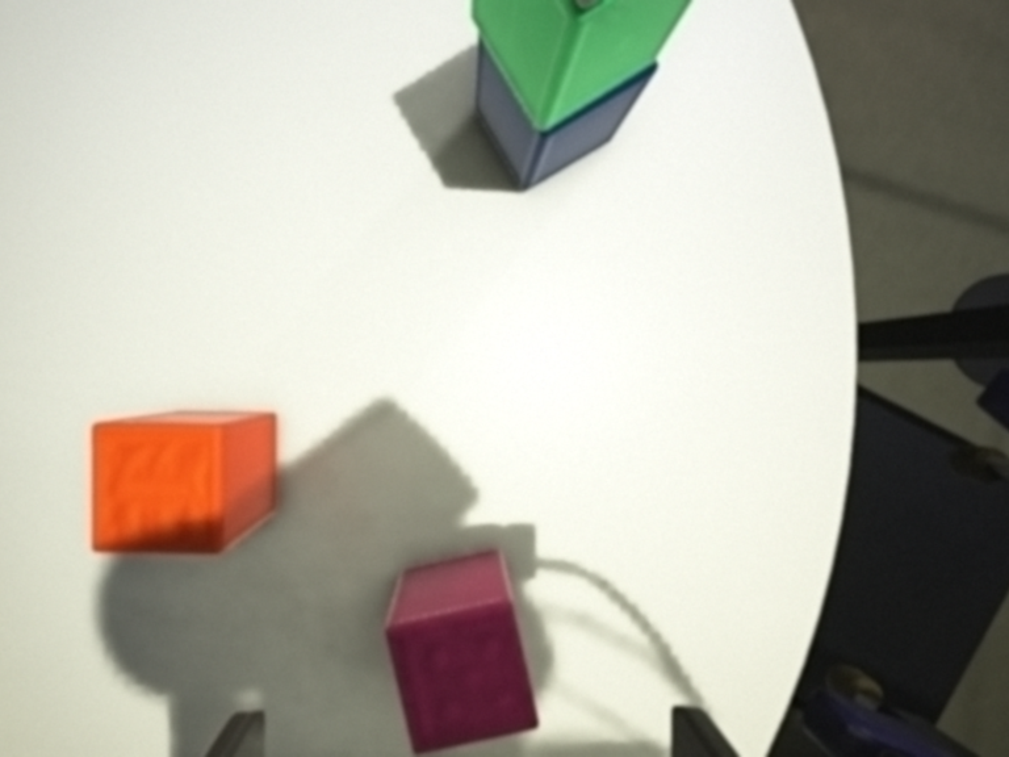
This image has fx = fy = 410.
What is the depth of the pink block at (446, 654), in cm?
16.0
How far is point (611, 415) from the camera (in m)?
0.212
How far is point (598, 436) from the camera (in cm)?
21.3
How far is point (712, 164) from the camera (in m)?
0.210
